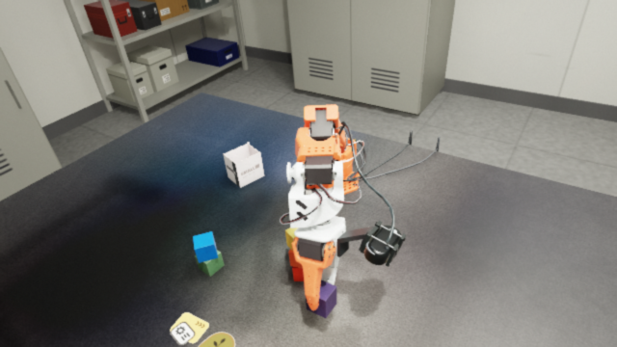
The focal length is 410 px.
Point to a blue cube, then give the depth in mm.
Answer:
(204, 249), 598 mm

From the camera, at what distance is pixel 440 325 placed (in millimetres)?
533

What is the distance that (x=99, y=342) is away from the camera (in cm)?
54.6

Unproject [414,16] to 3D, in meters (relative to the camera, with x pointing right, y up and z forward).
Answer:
(0.552, 0.819, 2.132)

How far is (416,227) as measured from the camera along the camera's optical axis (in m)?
0.681

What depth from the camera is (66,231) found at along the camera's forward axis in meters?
0.733

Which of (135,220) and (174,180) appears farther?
(174,180)

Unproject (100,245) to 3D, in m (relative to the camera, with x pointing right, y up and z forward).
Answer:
(-0.356, -0.123, 0.699)

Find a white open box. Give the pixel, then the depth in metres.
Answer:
[246,160], 0.785 metres

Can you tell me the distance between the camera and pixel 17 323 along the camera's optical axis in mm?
580

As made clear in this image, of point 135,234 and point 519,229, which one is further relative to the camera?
point 135,234

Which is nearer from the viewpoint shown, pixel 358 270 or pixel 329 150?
pixel 329 150

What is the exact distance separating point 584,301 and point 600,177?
5.525 ft

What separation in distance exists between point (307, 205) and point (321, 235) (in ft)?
0.123

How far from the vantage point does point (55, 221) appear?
0.759m

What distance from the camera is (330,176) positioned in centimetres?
45.5

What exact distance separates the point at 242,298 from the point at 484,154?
6.075 feet

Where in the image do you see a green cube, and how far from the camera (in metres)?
(211, 268), 0.621 metres

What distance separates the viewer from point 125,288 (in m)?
0.618

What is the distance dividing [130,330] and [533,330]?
0.532m
